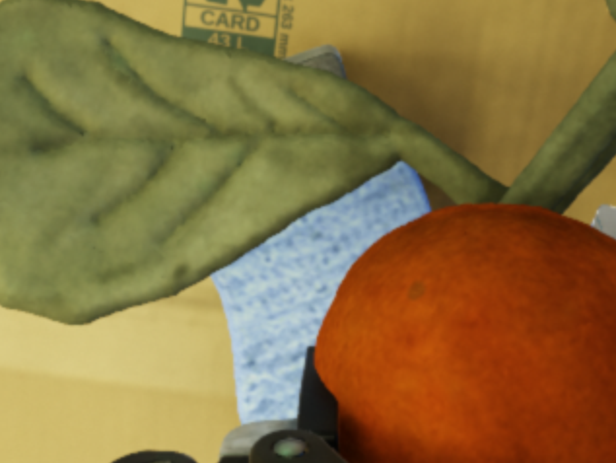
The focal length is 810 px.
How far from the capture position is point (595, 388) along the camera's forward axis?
11.9 centimetres

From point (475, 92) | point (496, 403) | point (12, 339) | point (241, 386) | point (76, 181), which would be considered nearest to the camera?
point (496, 403)

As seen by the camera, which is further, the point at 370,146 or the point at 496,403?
the point at 370,146

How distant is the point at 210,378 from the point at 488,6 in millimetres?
152

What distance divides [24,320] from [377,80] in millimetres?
143

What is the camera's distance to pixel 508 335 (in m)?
0.122

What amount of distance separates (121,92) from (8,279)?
43 millimetres

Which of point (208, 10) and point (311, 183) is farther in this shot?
point (208, 10)

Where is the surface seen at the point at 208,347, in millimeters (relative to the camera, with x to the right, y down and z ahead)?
(-34, 40, 279)

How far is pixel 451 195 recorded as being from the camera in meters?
0.164

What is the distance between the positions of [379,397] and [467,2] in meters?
0.155

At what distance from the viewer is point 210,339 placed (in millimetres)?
278

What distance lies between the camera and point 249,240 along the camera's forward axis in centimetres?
16.0

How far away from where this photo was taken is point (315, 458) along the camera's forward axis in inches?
4.51

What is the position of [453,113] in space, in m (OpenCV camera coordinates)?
(0.046, -0.037, 0.254)

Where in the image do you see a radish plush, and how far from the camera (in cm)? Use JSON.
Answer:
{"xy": [510, 349], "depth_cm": 12.1}

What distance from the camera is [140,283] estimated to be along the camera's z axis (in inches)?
6.03

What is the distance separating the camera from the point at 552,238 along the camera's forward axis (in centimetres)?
13.4
